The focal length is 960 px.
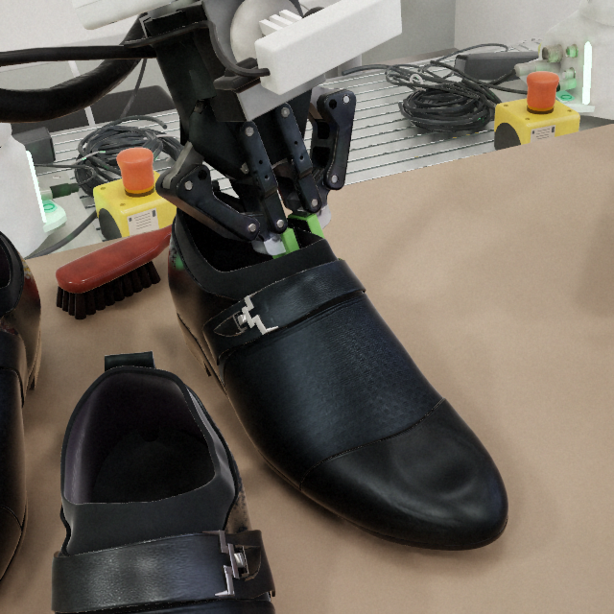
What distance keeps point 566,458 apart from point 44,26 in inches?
42.72

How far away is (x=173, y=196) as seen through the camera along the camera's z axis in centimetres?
51.2

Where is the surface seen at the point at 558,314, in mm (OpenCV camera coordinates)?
(167, 5, 632)

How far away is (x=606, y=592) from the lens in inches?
17.22

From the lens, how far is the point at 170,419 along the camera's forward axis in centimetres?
47.9

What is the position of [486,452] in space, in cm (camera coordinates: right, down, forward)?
(8.8, 7.1, 47.0)

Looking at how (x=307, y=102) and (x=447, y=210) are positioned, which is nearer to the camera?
(x=307, y=102)

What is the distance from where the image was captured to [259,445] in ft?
1.679

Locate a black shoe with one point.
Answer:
(342, 397)

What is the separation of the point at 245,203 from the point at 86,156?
2.044ft

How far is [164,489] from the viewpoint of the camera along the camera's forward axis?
18.19 inches

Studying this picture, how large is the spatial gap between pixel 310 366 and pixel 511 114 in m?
0.726

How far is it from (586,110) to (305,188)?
0.746 m

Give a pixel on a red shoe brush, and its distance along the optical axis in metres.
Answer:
[128, 256], 0.669 metres

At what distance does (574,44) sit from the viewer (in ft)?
3.910

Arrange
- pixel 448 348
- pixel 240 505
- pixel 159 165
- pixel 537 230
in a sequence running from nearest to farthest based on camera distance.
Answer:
pixel 240 505, pixel 448 348, pixel 537 230, pixel 159 165

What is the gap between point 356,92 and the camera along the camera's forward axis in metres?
1.385

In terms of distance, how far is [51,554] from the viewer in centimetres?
47.5

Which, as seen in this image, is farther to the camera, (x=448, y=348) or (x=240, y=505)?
(x=448, y=348)
